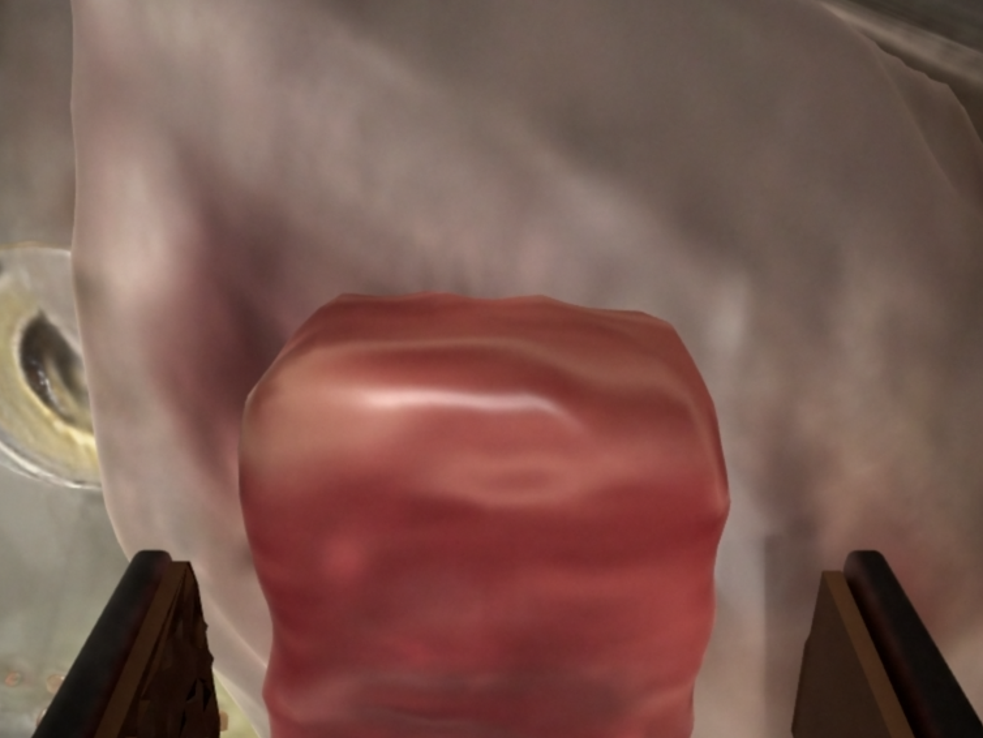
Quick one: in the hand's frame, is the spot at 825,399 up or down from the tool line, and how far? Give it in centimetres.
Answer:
The gripper should go 1.2 centimetres up.
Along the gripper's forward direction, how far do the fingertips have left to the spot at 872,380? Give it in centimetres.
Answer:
Roughly 3.7 centimetres ahead of the tips.
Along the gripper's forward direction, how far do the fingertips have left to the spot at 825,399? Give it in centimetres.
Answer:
Roughly 3.3 centimetres ahead of the tips.
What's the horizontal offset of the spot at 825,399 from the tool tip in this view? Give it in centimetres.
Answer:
It comes to 4.3 centimetres to the right.
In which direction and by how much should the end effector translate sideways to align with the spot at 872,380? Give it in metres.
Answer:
Close to 0.050 metres to the right.
